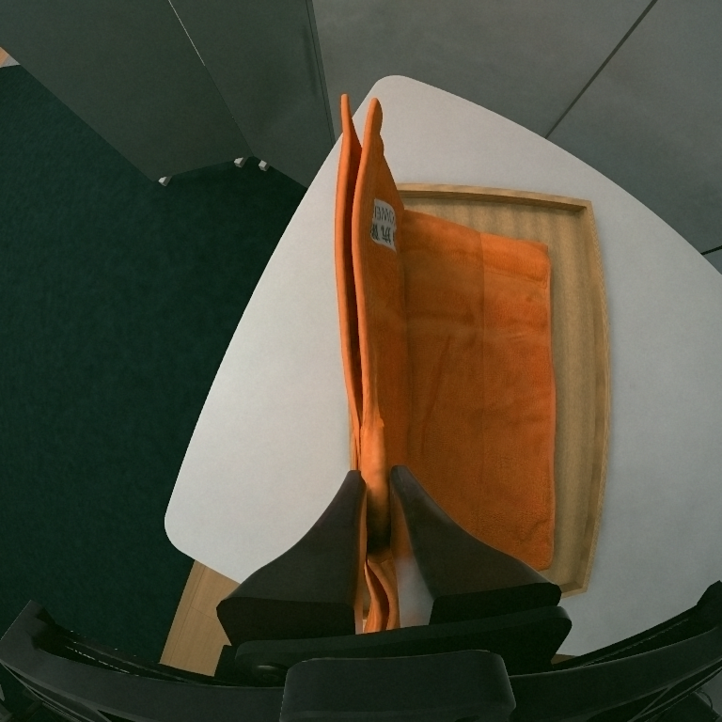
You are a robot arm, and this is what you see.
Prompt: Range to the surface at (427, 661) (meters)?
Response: 0.025 m

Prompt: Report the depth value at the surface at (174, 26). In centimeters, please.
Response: 47.8 cm

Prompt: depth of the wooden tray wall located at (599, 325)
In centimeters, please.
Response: 31.5 cm

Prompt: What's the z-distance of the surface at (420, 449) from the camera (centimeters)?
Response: 28.7 cm

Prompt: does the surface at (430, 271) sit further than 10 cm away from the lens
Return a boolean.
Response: True

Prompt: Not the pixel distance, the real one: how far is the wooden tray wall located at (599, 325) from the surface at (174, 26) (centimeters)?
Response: 94.4 cm

